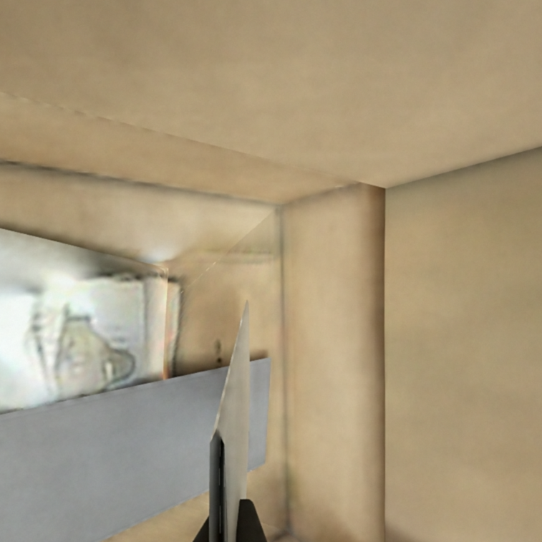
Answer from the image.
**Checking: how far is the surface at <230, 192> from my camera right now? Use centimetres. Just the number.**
25.0

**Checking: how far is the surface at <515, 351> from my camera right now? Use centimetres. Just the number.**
15.5

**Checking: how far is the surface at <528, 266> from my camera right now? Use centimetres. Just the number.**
15.2

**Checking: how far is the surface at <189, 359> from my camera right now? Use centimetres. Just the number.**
23.9

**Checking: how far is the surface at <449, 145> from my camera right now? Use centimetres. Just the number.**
14.4

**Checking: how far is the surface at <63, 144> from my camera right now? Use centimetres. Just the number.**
15.8

